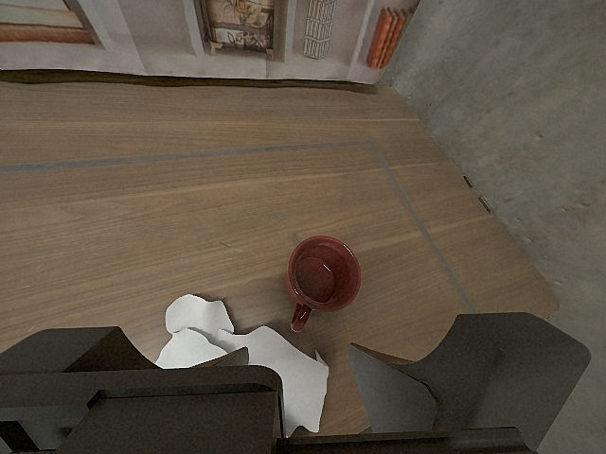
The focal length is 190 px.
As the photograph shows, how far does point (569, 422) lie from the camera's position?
394mm

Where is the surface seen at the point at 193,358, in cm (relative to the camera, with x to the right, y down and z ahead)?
(-12.0, 14.5, 20.5)

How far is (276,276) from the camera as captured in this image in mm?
290

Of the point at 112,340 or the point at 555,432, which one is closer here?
the point at 112,340

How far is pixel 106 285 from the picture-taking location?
242mm

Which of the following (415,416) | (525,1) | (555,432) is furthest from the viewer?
(555,432)

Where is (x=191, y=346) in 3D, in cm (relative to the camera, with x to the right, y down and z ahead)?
(-12.4, 13.3, 20.8)

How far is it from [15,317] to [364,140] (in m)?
0.640

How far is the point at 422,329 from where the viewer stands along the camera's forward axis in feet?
0.984

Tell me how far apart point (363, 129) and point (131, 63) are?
51.5 centimetres

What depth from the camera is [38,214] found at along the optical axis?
0.262m

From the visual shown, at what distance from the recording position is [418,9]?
539 millimetres

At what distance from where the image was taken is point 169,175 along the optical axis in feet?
1.074

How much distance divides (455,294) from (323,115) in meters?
0.494

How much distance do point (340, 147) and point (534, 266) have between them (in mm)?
497

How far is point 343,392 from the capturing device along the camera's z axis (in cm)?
24.3

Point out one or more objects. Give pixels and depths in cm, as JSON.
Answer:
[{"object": "red cup", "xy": [310, 278], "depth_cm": 29.4}]

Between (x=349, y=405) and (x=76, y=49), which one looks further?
(x=76, y=49)
